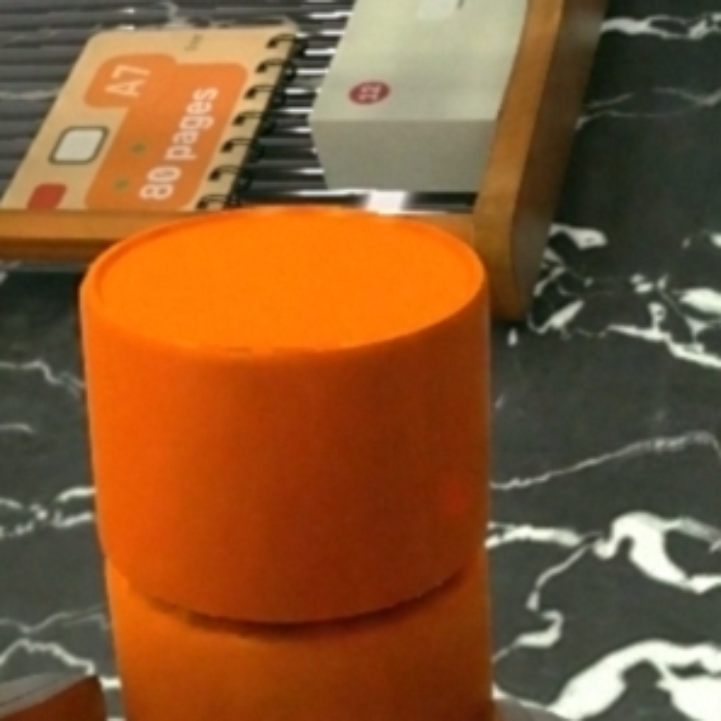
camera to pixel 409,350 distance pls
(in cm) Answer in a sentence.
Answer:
The camera is separated from pixel 409,350 by 10.4 centimetres.
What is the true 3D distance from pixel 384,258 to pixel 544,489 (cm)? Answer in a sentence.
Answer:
Pixel 544,489 lies at a distance from pixel 384,258 of about 32.2 centimetres.
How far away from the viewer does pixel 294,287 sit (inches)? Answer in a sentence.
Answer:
From where the picture was taken, pixel 294,287 is about 4.4 inches away.
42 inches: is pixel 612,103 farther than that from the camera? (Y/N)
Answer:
N
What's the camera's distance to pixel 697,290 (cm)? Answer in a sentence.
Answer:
The camera is separated from pixel 697,290 by 47.0 centimetres.
